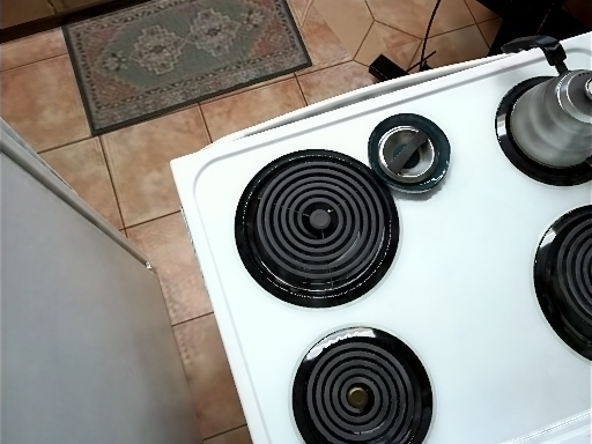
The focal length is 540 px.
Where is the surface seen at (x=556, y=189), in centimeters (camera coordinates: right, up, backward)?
(40.4, 5.1, -82.9)

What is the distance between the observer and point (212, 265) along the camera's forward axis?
30.77 inches

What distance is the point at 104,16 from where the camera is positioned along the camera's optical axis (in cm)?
195.1

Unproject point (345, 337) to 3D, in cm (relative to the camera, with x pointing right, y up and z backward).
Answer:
(6.9, -16.1, -75.1)

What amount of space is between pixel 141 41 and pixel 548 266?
1.627 m

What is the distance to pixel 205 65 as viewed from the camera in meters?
1.897

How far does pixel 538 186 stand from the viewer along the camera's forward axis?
2.724 ft

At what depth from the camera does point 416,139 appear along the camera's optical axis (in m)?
0.814

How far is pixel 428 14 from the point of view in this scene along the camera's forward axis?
197.6cm

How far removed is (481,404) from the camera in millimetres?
736

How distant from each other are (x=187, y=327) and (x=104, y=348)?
71.3 centimetres

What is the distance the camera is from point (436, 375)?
0.747m

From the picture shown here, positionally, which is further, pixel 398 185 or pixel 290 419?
pixel 398 185

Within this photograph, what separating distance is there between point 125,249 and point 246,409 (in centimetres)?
77.1

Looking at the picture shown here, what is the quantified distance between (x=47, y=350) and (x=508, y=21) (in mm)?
1279

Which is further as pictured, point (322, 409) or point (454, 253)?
point (454, 253)
